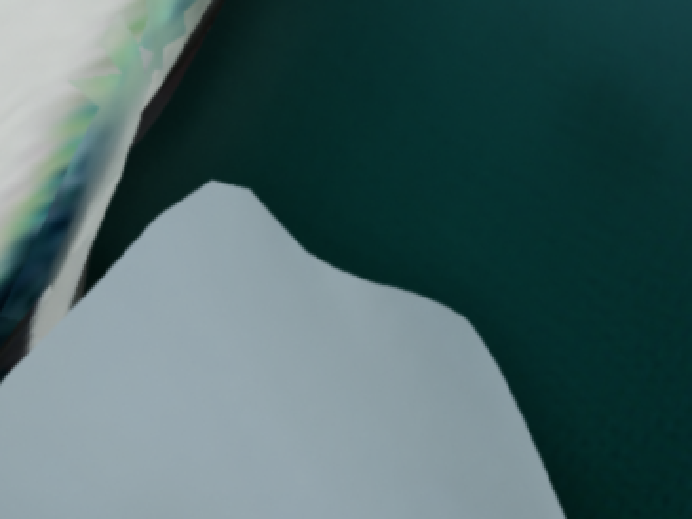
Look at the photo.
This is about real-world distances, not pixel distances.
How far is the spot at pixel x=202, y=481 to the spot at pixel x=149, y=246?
0.016 meters

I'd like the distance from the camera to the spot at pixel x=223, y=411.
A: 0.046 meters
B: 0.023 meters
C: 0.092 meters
C

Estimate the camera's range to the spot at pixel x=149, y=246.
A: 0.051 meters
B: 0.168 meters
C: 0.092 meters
C

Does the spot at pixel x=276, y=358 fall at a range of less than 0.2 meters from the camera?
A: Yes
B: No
A

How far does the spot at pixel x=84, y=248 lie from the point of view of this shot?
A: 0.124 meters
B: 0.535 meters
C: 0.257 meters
A

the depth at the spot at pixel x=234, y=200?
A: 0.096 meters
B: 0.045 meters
A

